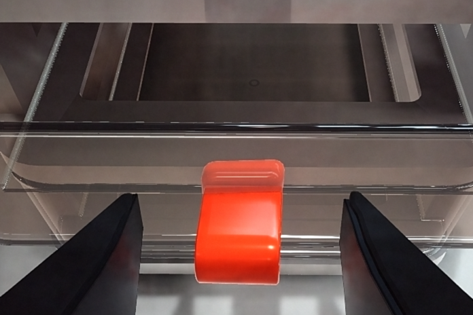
Prompt: how far r the fingers from the point at (191, 272)
(Unit: centimeters) Format: JSON
Response: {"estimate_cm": 8.0}

Prompt: How far ahead of your fingertips is the point at (402, 2), counting only the way the gripper faces? (Unit: centimeters) Format: JSON
Response: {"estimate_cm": 1.6}

Prompt: how far sideways is the point at (402, 2) from the tool tip
(Unit: centimeters) Format: JSON Positive means left.
Response: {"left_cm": -2.8}

